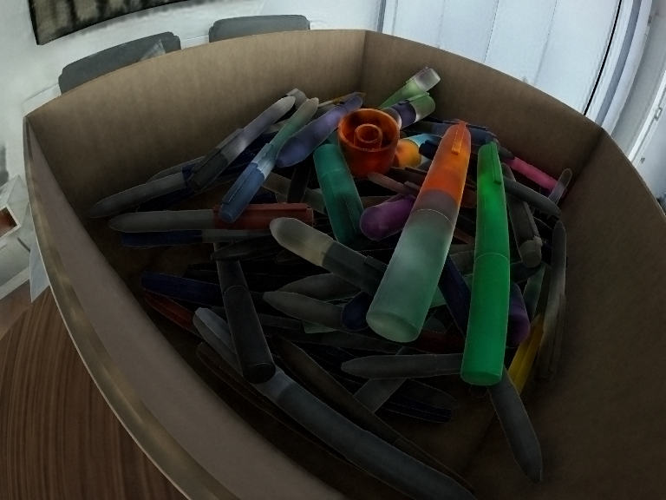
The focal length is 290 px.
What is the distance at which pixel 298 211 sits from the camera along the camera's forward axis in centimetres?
9.9

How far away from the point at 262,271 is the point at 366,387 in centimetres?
6.7

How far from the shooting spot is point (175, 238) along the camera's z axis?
0.112 metres

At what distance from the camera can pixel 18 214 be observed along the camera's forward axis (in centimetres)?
77.5

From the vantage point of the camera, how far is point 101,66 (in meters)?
0.776

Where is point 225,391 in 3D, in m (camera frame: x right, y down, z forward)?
(-0.046, 0.060, 0.106)

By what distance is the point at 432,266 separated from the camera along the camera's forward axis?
0.068 meters

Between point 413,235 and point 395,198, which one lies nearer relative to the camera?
point 413,235

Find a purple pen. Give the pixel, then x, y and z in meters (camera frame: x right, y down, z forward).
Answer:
[320, 127], at (-0.006, -0.055, 0.121)

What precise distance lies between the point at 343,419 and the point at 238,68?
16.2 centimetres

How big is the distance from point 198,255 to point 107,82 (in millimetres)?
105

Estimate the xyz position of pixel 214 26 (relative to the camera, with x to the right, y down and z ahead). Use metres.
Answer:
(-0.588, -1.109, 1.036)

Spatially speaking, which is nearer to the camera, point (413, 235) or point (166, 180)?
point (413, 235)

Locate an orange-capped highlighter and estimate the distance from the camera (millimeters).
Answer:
(427,226), 74 millimeters

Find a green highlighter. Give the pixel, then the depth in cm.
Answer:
(485, 308), 6.4 cm

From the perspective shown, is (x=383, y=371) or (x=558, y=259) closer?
(x=383, y=371)

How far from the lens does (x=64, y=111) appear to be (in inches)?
2.60

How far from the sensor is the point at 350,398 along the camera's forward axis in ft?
0.278

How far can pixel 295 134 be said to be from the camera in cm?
10.9
